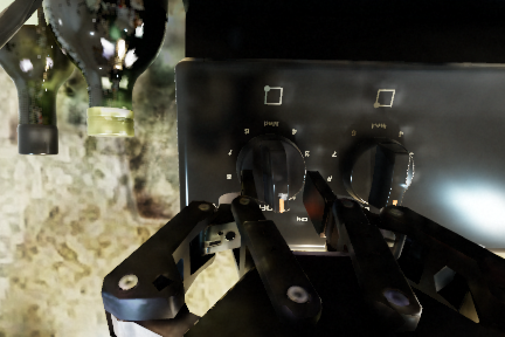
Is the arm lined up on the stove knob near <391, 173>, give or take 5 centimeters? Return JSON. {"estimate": false}
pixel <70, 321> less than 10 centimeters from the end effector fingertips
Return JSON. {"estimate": false}
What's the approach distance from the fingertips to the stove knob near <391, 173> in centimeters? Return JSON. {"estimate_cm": 0.5}
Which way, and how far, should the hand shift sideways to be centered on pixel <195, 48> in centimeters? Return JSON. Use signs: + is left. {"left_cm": 5.8}
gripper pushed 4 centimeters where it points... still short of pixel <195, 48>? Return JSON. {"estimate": true}
